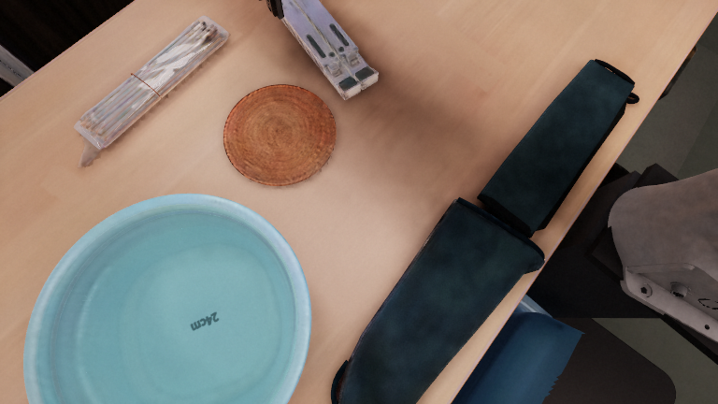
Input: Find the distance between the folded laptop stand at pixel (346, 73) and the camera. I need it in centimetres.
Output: 52.8 centimeters
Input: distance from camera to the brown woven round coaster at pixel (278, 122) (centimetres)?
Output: 50.4 centimeters
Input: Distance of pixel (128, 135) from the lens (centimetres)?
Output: 49.6 centimeters
